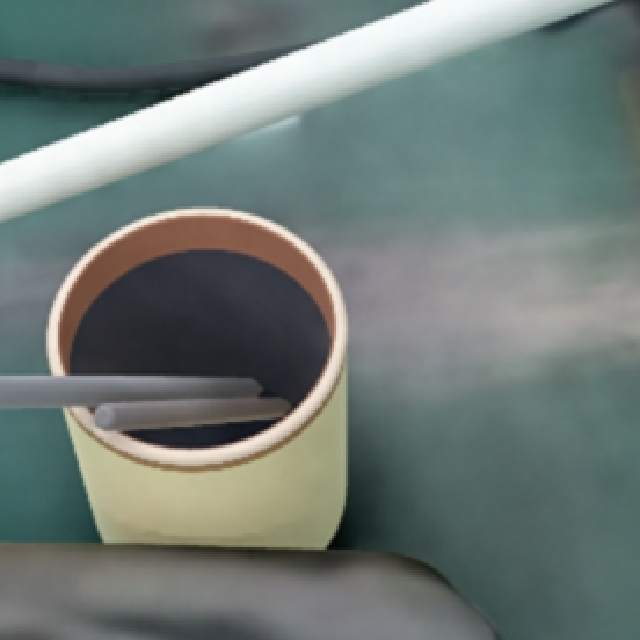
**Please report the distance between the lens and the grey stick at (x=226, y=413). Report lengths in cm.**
39.9cm

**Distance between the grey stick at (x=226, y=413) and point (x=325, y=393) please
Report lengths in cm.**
3.1cm

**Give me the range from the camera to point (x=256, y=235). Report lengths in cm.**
39.2cm

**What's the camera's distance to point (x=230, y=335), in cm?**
41.9cm

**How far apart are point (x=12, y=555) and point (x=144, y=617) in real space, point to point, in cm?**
2.6cm

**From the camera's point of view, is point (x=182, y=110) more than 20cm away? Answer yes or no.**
Yes

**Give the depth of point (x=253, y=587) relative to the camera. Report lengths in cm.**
37.9cm

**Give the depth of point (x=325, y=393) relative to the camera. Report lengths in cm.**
37.3cm

